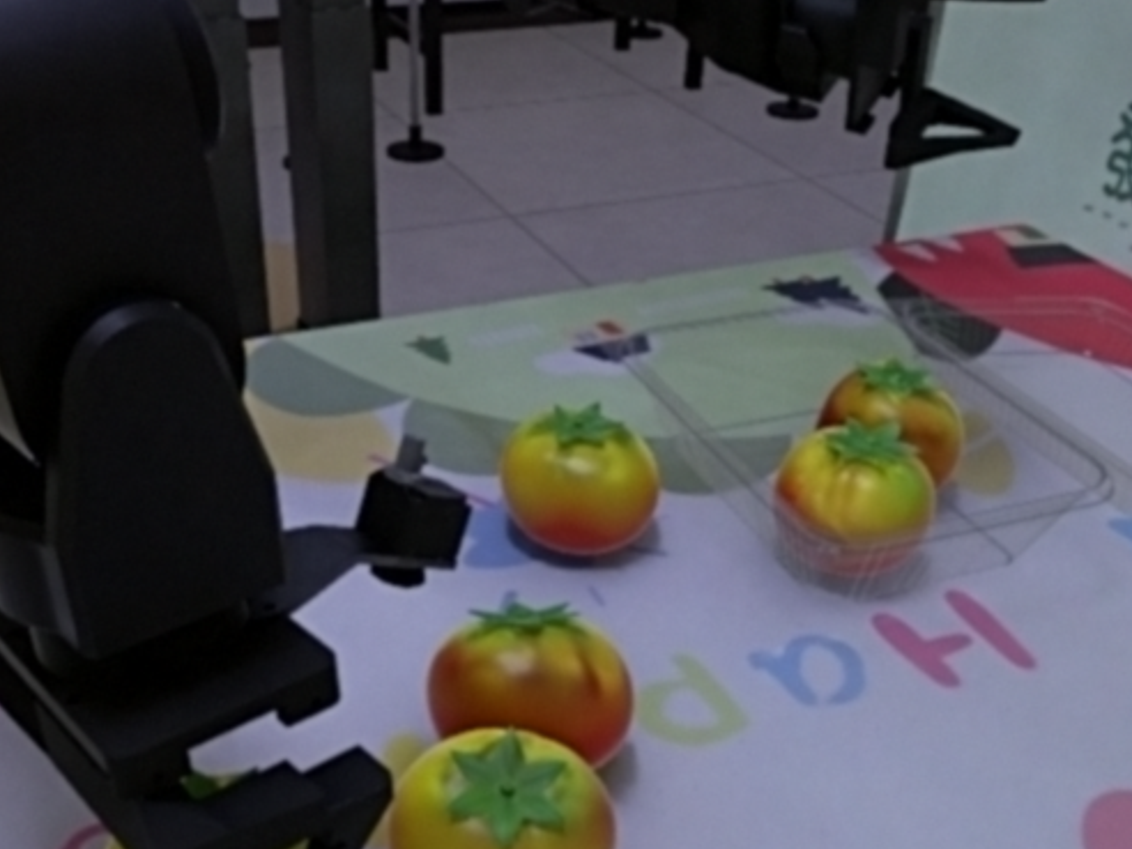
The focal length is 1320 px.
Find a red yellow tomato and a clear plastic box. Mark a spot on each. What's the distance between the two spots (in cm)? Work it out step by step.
Red yellow tomato: pixel (511, 801), depth ≈ 41.4 cm
Clear plastic box: pixel (1050, 417), depth ≈ 64.7 cm
Gap across the image ≈ 30.3 cm
Depth gap = 64.7 - 41.4 = 23.3 cm
Straight-line distance = √(gap across the image² + depth gap²) = √(30.3² + 23.3²) = 38.2 cm
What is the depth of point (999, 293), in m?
0.891
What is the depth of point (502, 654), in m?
0.465
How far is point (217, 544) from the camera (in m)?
0.321
